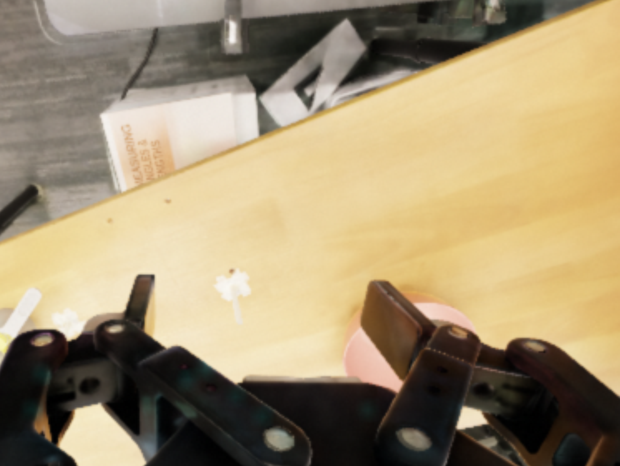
Need the farther of pixel (419, 92) and pixel (15, 152) from the camera.

pixel (15, 152)

What's the extra depth of pixel (9, 185) beyond pixel (572, 243)? Measure in metres. A rough figure will do. Digits only.

0.45

Is pixel (226, 426) nearer to the camera than the grey measuring cup at (22, 320), or the other way round?

pixel (226, 426)

the depth at pixel (517, 210)? Measure in metres. A rough figure will do. Digits only.

0.59

distance camera pixel (88, 220)
Measure in metres. A rough figure will do. Digits only.

0.46

